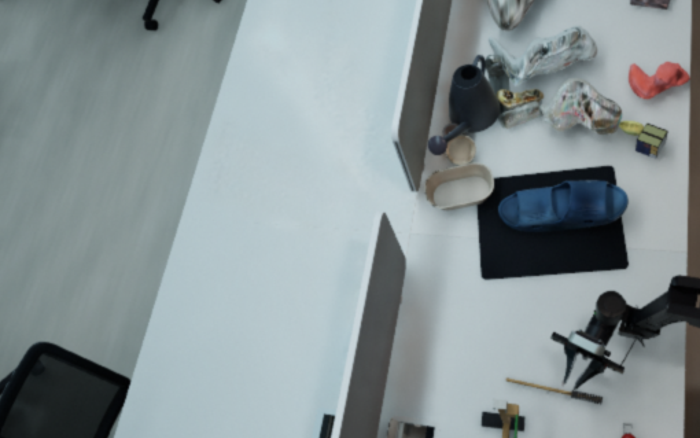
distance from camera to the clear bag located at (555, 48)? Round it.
2.1 m
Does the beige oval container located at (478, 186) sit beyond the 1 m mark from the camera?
Yes
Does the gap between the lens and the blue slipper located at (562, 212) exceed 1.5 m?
Yes
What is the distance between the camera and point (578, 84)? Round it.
2.1 m
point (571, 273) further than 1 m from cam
Yes
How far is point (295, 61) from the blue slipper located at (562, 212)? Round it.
1.0 m
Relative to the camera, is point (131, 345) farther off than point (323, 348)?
Yes
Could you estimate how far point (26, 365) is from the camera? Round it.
2.0 m
